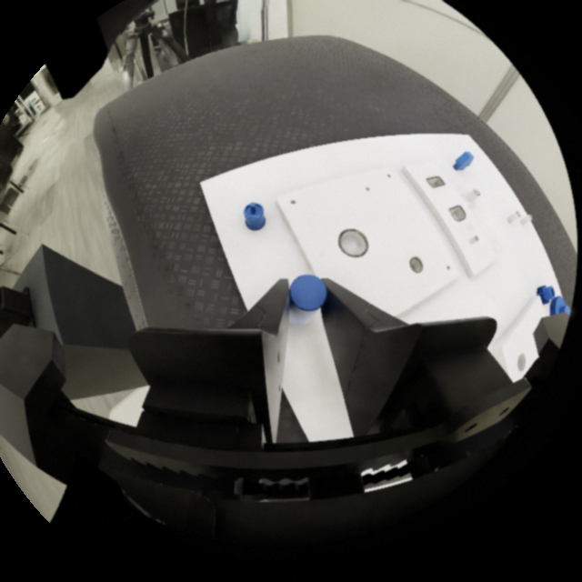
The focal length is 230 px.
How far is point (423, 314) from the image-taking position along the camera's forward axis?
14.7 centimetres

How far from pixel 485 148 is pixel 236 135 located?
378mm

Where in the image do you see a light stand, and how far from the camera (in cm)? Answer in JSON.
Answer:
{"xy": [182, 55], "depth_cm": 29.5}

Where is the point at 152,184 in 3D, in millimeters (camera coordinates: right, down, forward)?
(-130, -100, 173)

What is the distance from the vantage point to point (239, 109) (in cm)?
20.4

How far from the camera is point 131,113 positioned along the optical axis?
0.210m

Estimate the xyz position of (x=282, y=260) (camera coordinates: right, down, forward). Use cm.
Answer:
(-0.6, -2.0, 15.2)

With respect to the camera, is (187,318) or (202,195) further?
(202,195)

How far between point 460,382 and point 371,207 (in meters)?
0.147

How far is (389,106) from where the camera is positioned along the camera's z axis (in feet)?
0.738

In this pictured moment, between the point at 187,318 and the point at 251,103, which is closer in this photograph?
the point at 187,318

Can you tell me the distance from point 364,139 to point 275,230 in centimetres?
14.3

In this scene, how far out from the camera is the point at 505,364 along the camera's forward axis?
0.417ft

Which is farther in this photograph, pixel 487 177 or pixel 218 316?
pixel 487 177

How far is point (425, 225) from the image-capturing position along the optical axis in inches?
6.16

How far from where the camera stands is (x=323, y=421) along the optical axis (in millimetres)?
127

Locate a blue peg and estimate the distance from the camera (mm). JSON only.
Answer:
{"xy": [301, 306], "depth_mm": 94}

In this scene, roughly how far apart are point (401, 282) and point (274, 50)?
1.608 feet

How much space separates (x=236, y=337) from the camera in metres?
0.038
